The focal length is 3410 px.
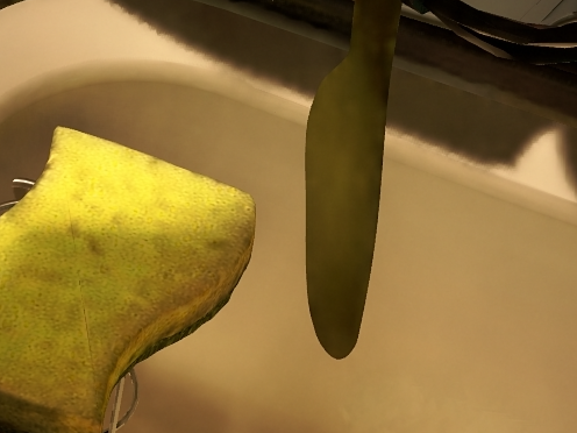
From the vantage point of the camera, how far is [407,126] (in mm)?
1099

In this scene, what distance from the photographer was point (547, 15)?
41.54 inches

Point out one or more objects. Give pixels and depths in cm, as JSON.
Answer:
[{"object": "yellow sponge", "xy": [78, 306], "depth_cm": 104.2}, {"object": "wire sink caddy", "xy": [112, 432], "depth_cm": 109.5}, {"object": "yellow utensil", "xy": [337, 270], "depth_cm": 88.9}]

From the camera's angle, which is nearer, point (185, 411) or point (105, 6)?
point (105, 6)

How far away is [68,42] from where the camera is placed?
110.4cm

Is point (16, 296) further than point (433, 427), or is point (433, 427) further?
point (433, 427)

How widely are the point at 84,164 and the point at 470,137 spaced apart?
0.407 ft

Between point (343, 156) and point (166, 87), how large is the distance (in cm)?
22.8

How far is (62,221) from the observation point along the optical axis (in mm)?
1066

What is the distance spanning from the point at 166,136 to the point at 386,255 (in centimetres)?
8.3

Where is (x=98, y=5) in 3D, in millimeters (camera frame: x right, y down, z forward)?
(-62, -69, 1110)

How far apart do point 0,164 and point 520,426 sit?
0.649 ft

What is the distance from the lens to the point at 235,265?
106.7cm

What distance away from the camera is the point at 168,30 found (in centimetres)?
111.3

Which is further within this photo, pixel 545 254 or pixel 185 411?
pixel 185 411

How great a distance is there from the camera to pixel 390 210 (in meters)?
1.11

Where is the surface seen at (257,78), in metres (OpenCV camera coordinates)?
(-0.010, -0.045, 1.109)

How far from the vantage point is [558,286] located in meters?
1.11
